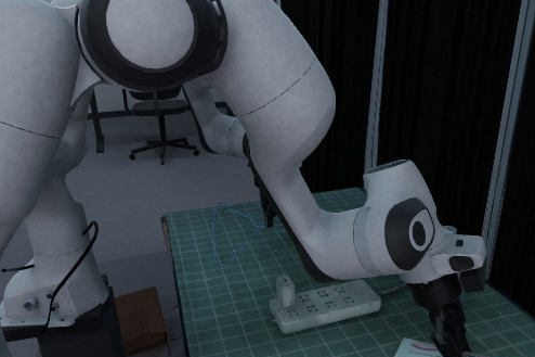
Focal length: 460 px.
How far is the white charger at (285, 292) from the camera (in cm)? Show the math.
Actual size ≈ 6.6 cm
Endpoints: (285, 274), (285, 307)
Size in the image = 307 - 274 = 33 px
Distance = focal length * actual size / size in the image = 460 * 6.6 / 33 = 92.0 cm
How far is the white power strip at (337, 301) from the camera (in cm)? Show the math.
Actual size ≈ 23.5 cm
Endpoints: (272, 318), (376, 292)
Size in the image = sqrt((376 - 272)^2 + (318 - 292)^2) = 107 px
Distance = focal length * actual size / size in the image = 460 * 23.5 / 107 = 101.0 cm
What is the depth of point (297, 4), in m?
1.95
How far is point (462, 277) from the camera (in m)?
0.64
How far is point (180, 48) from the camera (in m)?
0.37
